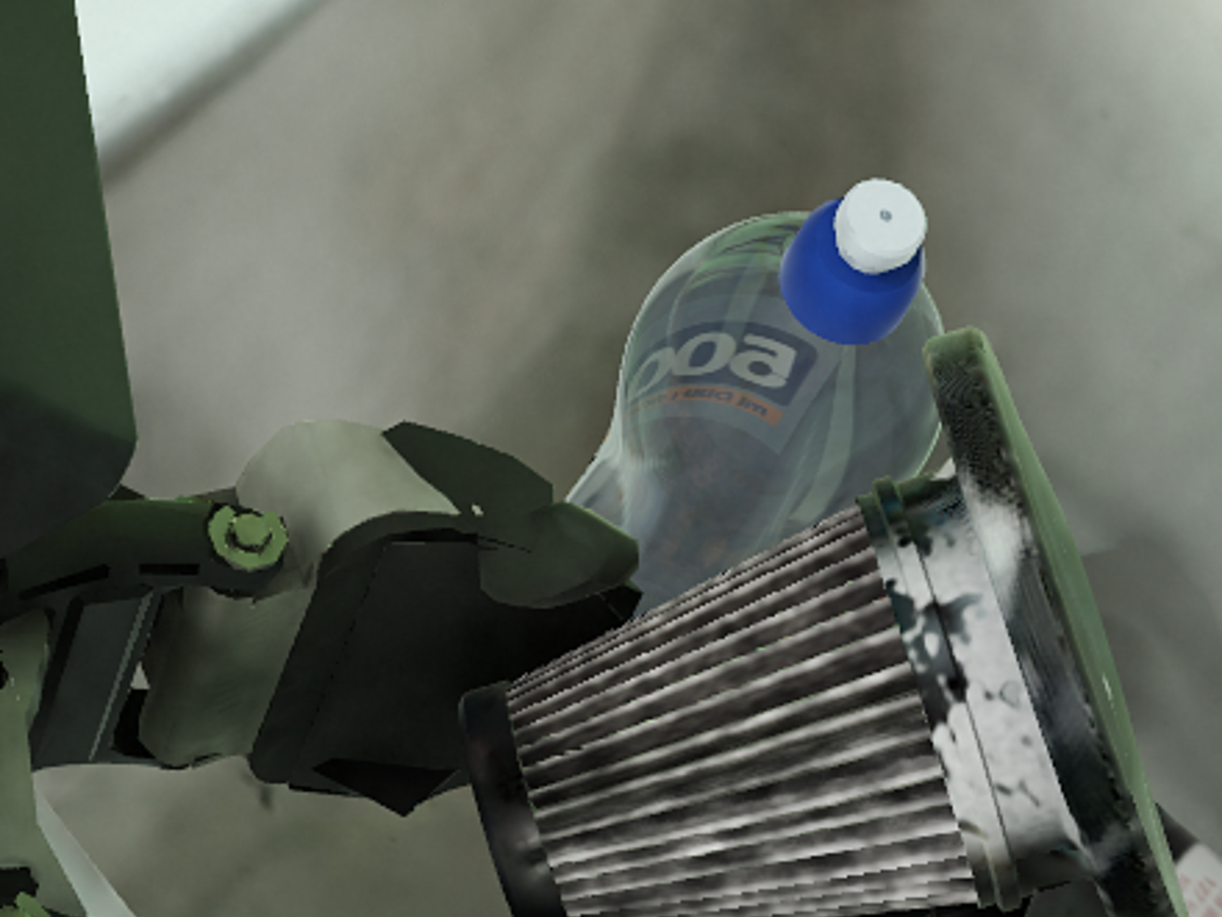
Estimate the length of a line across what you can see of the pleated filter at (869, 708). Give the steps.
True size ~ 7.5 cm
Edge pixels: (483, 825), (1104, 638)
Size in pixels = sqrt((1104 - 483)**2 + (825 - 638)**2) = 649 px
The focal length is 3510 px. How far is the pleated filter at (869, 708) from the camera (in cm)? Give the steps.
Distance = focal length * true size / size in pixels = 3510 * 7.5 / 649 = 40.6 cm
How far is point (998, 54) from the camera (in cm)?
69.5
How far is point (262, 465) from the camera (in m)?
0.410
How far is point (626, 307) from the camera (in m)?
0.826
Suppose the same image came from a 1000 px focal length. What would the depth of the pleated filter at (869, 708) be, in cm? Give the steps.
Distance = focal length * true size / size in pixels = 1000 * 7.5 / 649 = 11.6 cm
